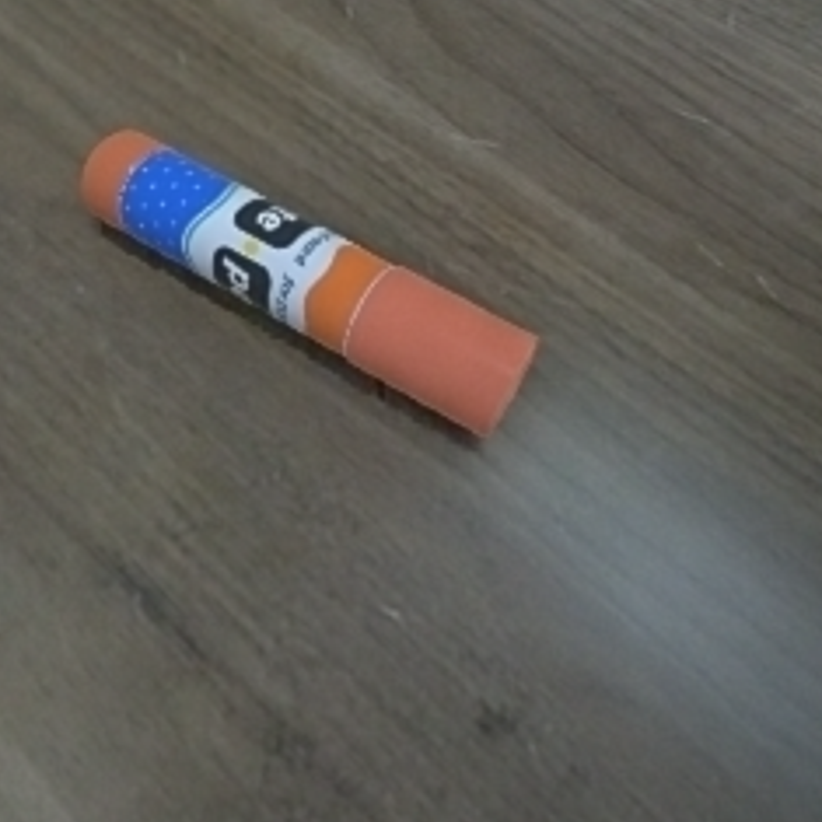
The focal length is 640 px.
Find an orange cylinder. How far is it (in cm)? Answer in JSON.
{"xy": [466, 344], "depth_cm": 13.0}
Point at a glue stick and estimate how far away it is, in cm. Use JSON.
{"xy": [222, 222], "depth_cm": 14.4}
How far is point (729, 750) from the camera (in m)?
0.125
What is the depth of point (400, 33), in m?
0.190
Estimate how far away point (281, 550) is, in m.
0.142
